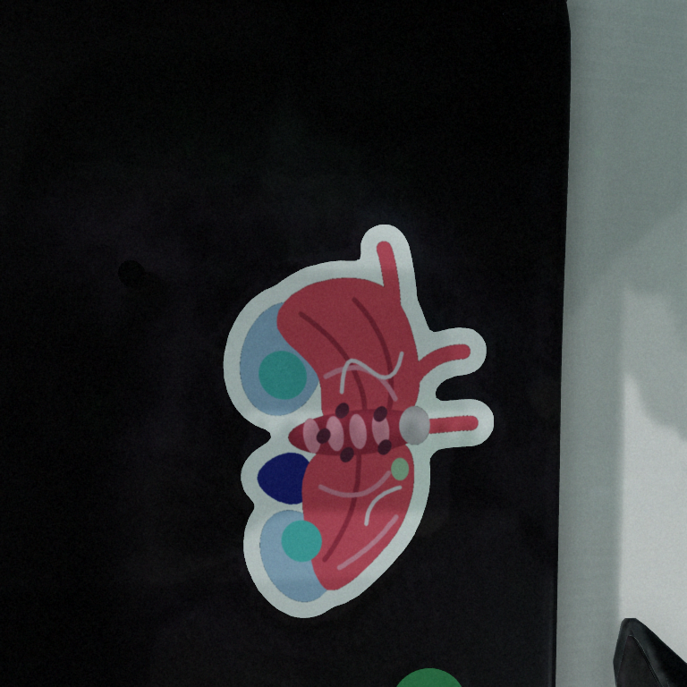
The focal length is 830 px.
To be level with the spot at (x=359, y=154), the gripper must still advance 3 centimeters.
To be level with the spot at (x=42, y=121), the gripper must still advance 3 centimeters.
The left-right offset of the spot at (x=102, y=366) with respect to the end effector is 2 centimeters to the left.
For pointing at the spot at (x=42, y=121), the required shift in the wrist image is up.
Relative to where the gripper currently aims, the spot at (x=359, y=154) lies 1 centimeter to the right and 6 centimeters up.
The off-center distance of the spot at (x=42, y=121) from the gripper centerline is 3 centimeters to the left.
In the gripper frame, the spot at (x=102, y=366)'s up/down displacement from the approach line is 3 centimeters up.
